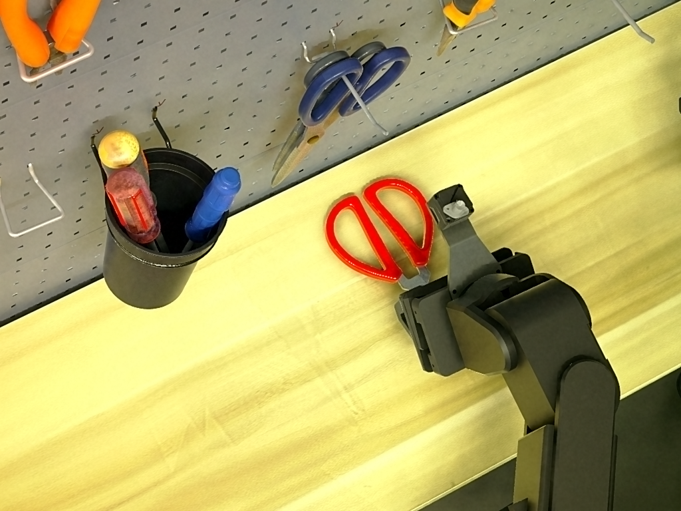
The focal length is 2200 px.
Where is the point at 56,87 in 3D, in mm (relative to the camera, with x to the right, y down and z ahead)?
(-180, -107, 1398)

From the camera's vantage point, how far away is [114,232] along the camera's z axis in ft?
4.890

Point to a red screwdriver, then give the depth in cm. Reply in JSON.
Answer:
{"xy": [128, 197], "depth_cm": 143.6}

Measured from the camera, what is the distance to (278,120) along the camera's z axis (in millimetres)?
1682

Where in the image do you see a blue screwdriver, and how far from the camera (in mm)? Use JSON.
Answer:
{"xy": [223, 185], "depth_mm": 1461}

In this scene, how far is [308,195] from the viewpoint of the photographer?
1.824m

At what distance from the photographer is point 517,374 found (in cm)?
161.9

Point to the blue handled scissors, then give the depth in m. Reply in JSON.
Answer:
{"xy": [338, 99], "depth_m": 1.590}

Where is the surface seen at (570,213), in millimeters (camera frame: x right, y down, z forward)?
(195, -36, 1864)

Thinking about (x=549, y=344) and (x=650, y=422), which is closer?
(x=549, y=344)

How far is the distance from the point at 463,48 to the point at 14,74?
0.519 meters

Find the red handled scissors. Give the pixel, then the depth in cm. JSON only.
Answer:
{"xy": [409, 245], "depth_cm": 181.4}

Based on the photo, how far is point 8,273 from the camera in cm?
165.9

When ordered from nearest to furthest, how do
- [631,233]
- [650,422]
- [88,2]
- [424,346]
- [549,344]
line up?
[88,2]
[549,344]
[424,346]
[631,233]
[650,422]

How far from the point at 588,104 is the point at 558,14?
0.369ft

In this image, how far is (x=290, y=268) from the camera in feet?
5.897

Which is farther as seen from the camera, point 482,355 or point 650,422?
point 650,422

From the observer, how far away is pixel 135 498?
5.588ft

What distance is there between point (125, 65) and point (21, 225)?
206 millimetres

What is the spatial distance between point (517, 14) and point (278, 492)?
1.396 ft

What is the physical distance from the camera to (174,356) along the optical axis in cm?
175.1
